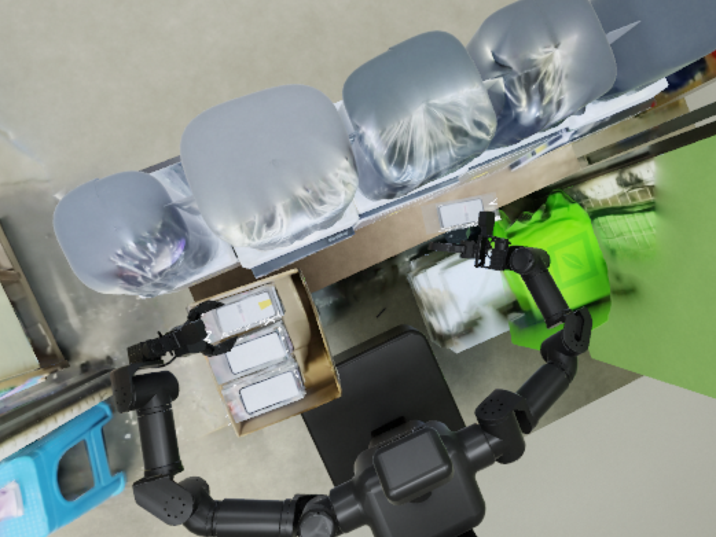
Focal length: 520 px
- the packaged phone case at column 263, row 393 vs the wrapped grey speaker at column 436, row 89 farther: packaged phone case
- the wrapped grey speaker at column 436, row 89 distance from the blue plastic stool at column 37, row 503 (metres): 1.85
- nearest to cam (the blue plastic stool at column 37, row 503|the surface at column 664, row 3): surface at column 664, row 3
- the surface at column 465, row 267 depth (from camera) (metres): 2.09
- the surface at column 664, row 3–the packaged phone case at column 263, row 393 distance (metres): 1.35
